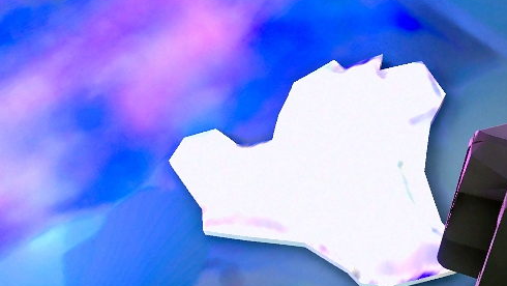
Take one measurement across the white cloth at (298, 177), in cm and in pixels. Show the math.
Real size ~ 14.1 cm
Endpoints: (184, 184), (424, 170)
Apparent size = sqrt((424 - 184)**2 + (184 - 170)**2) = 240 px
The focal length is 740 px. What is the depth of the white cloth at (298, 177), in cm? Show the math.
Depth = focal length * real size / apparent size = 740 * 14.1 / 240 = 43.5 cm
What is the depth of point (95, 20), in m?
0.498
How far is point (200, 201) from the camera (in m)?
0.433
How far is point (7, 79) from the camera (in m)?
0.484
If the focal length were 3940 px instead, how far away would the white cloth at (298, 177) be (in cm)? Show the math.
Depth = focal length * real size / apparent size = 3940 * 14.1 / 240 = 231.5 cm
